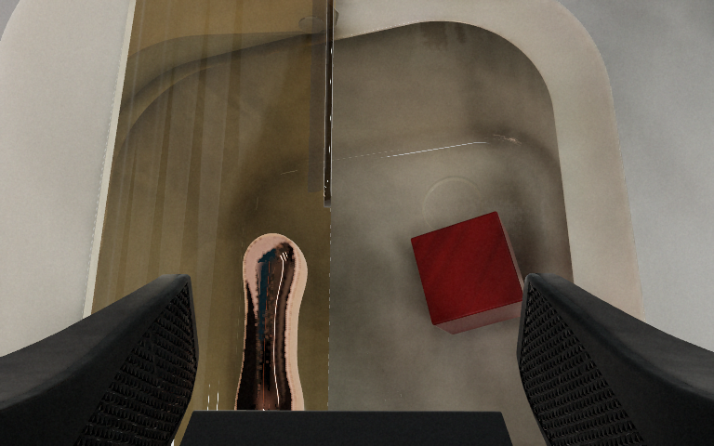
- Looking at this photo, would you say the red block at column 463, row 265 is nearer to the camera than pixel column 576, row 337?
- no
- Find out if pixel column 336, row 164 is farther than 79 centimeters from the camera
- no
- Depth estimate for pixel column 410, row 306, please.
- about 0.375 meters
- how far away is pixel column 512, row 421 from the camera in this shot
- about 0.338 meters
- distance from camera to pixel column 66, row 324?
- about 0.136 meters
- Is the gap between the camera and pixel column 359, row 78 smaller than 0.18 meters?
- no
